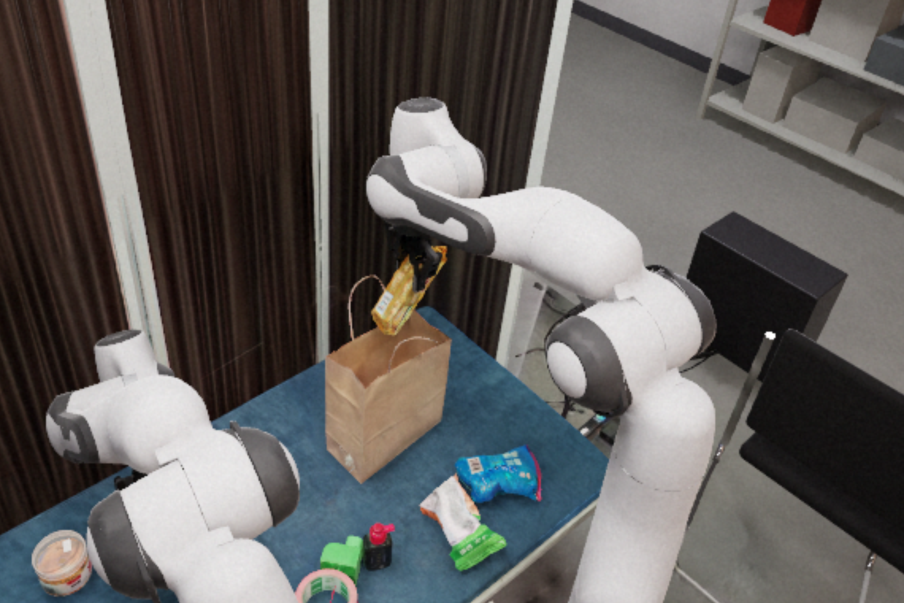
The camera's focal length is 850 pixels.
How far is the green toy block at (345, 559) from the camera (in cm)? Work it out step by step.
Real span ≈ 6.4 cm
Edge pixels: (322, 556), (359, 561)
Span in the image = √((359 - 322)² + (561 - 556)²) = 37 px
Depth = focal length · real span / span in the image = 850 · 6.4 / 37 = 147.0 cm
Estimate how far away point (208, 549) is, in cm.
82.9
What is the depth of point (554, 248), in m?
1.003
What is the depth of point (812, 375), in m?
1.762
